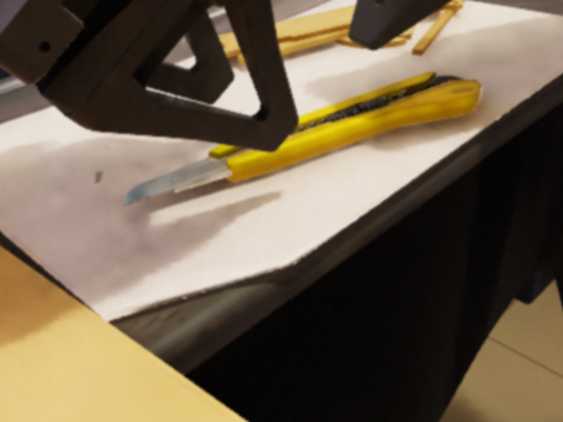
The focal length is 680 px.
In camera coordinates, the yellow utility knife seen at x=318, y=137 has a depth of 25.3 cm.
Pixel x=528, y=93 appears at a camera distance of 29.4 cm.
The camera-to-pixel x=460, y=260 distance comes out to 29.4 cm.
